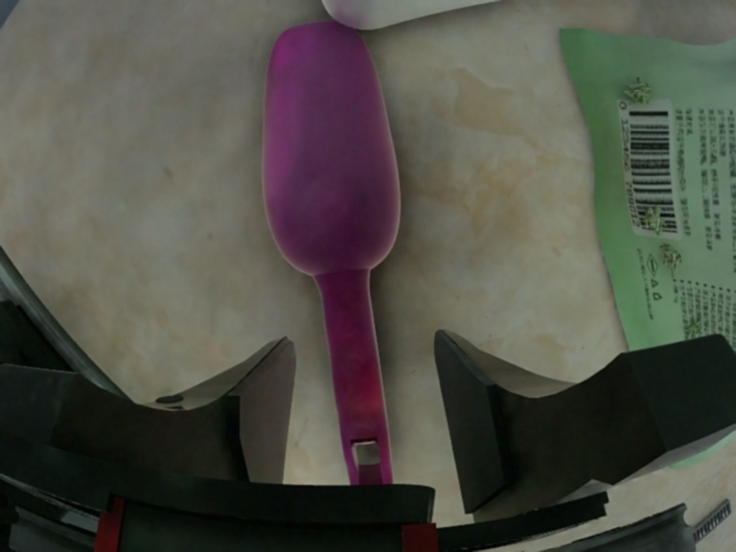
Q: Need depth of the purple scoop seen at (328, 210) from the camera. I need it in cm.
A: 12.7 cm
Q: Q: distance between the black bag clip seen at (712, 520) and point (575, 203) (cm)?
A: 35.3 cm
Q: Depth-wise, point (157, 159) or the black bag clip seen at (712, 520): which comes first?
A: point (157, 159)
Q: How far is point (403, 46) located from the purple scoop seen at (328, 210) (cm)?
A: 10.0 cm
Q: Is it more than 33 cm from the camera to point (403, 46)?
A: nope
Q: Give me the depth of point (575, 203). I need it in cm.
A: 17.1 cm
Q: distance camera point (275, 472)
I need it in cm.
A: 10.8 cm
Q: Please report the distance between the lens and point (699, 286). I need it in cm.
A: 13.4 cm
